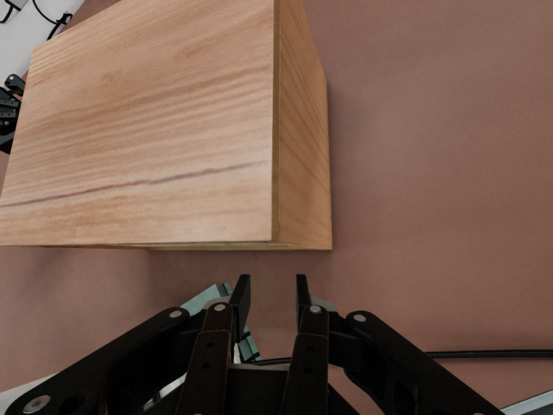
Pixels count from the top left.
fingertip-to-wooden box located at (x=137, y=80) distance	0.221 m
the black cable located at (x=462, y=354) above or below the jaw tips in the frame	below
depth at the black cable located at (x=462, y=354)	0.253 m
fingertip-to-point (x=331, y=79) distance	0.347 m
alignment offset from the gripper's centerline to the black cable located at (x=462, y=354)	right: 0.186 m; down: 0.110 m
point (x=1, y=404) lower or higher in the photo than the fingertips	lower
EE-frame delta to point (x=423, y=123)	right: 0.183 m; up: 0.131 m; forward: 0.198 m
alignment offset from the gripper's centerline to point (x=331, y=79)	right: 0.075 m; up: 0.207 m
